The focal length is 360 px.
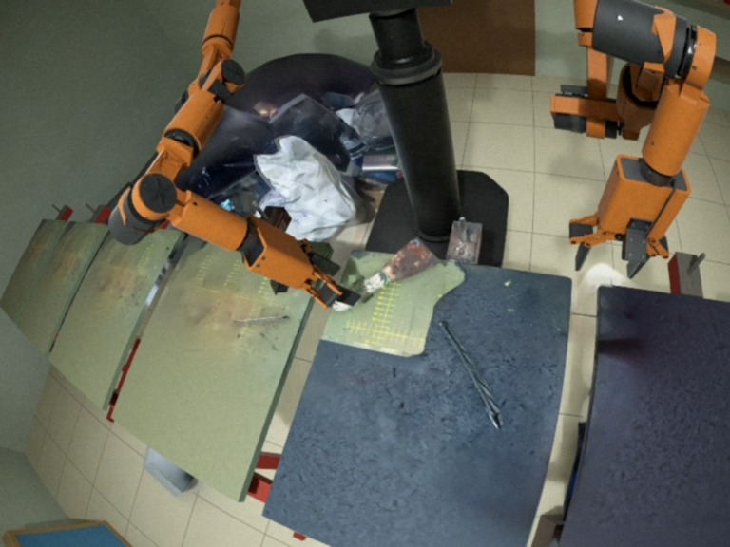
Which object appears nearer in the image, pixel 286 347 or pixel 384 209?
pixel 286 347

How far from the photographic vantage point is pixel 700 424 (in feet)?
1.17

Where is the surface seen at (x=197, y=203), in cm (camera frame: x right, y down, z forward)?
(-18.1, -7.5, 36.0)

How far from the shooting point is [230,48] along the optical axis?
0.57 m

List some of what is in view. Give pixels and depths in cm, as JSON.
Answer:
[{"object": "rusty scraper", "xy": [412, 260], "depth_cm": 63.5}, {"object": "green board", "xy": [201, 424], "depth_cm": 58.8}]

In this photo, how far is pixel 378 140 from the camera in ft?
5.24

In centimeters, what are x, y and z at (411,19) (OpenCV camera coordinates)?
(9.2, -50.6, 59.9)

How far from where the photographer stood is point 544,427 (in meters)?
0.44

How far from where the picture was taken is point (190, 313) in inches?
28.49

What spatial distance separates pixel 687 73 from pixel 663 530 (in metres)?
0.57

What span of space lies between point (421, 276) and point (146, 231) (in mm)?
435

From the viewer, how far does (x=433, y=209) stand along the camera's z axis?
41.78 inches

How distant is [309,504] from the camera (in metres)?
0.47

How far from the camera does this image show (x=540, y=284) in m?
0.55

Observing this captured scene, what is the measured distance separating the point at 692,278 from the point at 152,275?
119.4 cm

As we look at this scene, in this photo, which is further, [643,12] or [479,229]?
[479,229]

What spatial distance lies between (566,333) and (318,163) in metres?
1.20
